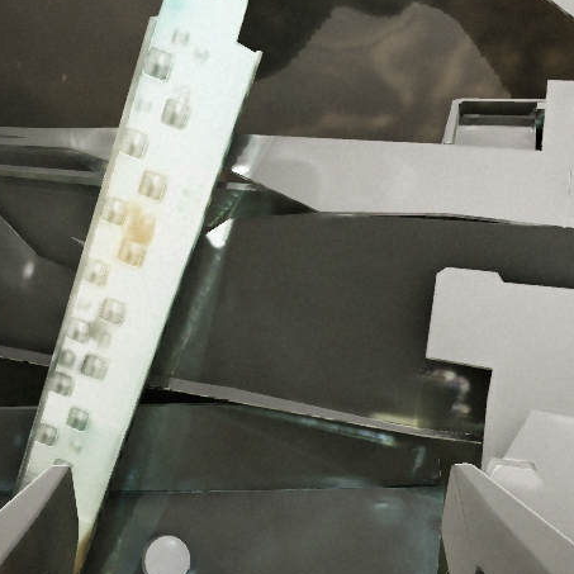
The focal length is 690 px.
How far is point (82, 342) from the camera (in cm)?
25.8
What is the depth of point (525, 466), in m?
0.186
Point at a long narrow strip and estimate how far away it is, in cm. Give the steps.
Position in the image: (114, 369)
Opposite edges: (80, 261), (178, 294)
Apparent size = sqrt((178 - 80)^2 + (294 - 261)^2) = 103 px
Actual size: about 3.8 cm
Depth = focal length * actual size / apparent size = 690 * 3.8 / 103 = 25.5 cm
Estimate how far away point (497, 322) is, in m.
0.202
